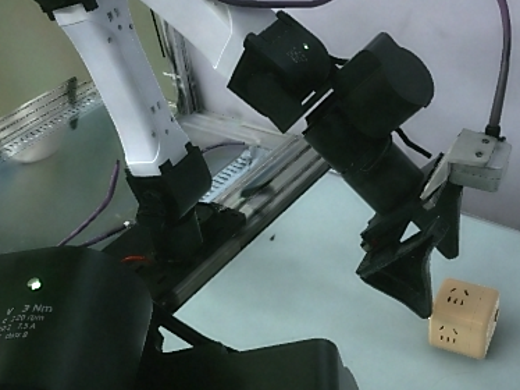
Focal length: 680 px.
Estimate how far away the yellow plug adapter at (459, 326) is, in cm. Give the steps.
Physical size: about 7.3 cm
Endpoints: (453, 350), (472, 283)
Size in the image = sqrt((472 - 453)^2 + (350 - 283)^2) = 70 px
Distance = focal length * physical size / size in the image = 680 * 7.3 / 70 = 70.9 cm
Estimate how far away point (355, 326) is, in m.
0.756
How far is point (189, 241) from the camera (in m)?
0.841
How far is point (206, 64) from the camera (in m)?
1.119
